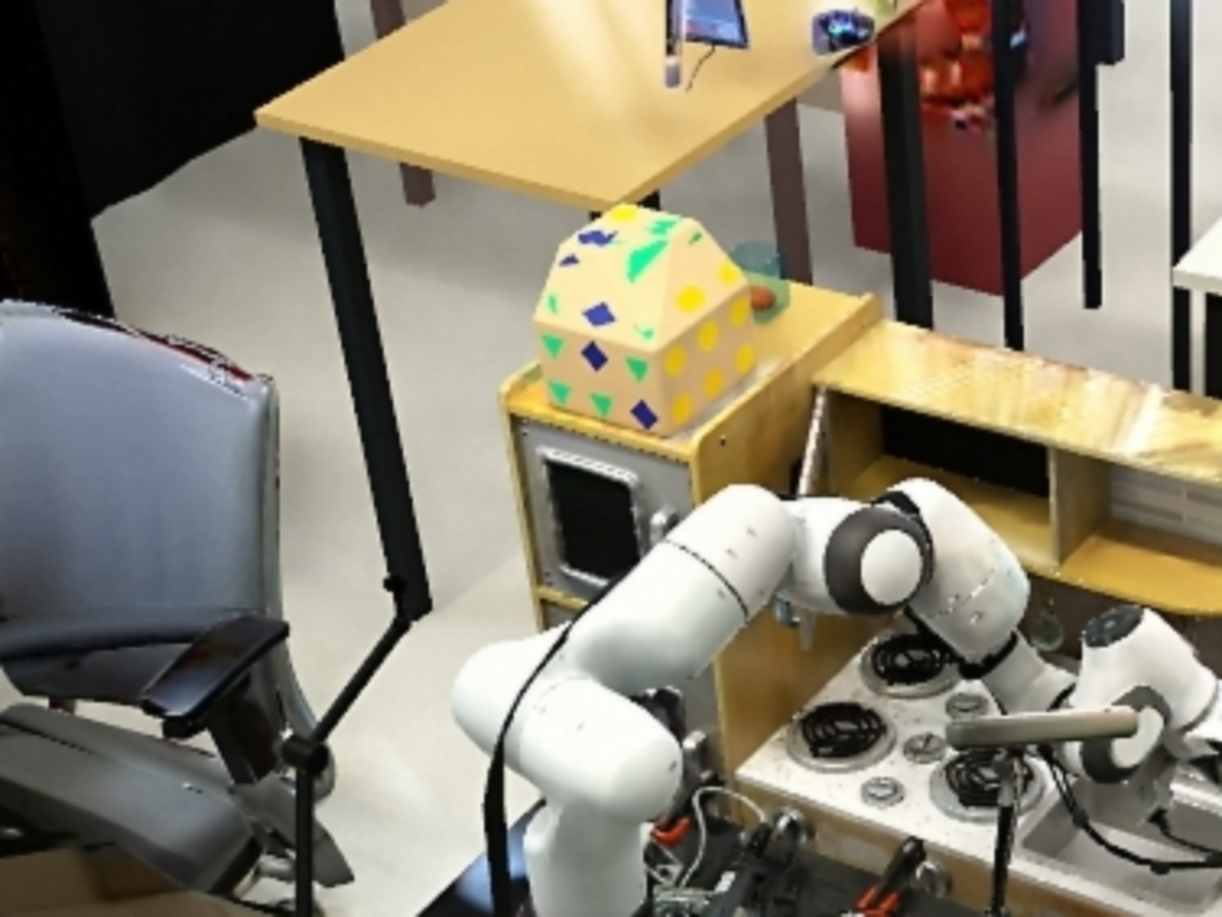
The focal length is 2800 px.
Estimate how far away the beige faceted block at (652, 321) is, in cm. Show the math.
Actual size: about 25.5 cm
Opposite edges: (543, 290), (757, 351)
Size in pixels = sqrt((757 - 543)^2 + (351 - 290)^2) = 223 px
Depth = focal length * actual size / size in pixels = 2800 * 25.5 / 223 = 320.2 cm
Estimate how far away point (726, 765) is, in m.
3.346
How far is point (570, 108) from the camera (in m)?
4.056
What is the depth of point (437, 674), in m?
4.567
